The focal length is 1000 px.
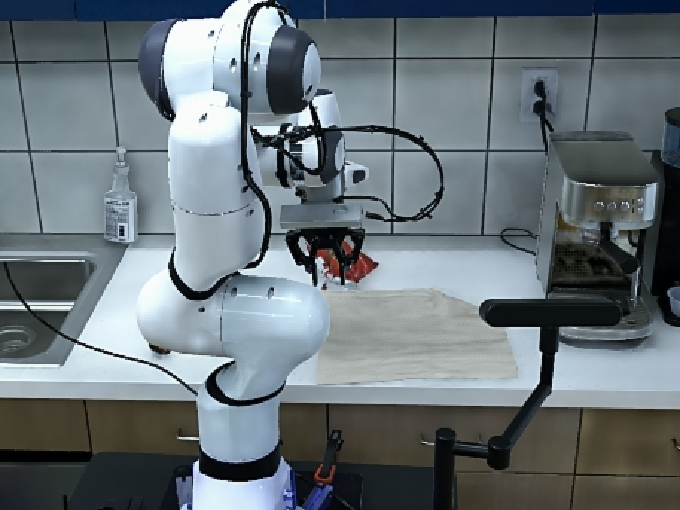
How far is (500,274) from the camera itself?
2084mm

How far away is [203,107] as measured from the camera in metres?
1.131

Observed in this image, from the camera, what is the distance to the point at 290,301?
4.102 ft

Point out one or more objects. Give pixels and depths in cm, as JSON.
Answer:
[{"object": "beige cloth", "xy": [423, 335], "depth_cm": 184.6}]

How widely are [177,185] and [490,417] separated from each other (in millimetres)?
839

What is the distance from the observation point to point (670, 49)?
206.8 cm

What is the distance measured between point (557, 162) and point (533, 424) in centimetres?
47.9

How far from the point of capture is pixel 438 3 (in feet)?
5.494

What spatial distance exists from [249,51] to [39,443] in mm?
1015

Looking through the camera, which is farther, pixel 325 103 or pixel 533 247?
pixel 533 247

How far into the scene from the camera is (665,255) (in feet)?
6.374

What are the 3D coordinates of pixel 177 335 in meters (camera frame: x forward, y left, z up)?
(1.267, 0.207, -0.102)

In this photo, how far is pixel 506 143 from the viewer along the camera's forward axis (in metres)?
2.163

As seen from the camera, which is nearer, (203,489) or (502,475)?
(203,489)

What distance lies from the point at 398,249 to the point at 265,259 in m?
0.293

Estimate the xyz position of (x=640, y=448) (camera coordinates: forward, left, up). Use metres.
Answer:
(1.768, -0.526, -0.339)

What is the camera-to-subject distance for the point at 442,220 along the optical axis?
2245 mm

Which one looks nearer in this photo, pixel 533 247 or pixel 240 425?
pixel 240 425
